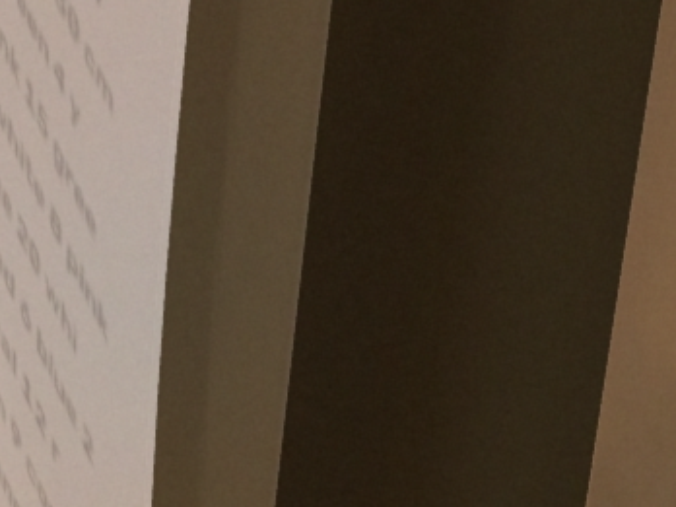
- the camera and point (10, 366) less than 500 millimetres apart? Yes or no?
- no
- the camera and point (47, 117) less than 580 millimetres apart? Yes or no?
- no
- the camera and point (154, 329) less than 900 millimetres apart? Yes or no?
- no
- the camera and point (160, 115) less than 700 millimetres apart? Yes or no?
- no
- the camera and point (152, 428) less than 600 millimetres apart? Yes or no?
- no
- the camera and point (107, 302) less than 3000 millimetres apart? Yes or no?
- yes
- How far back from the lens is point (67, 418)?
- 1200 millimetres
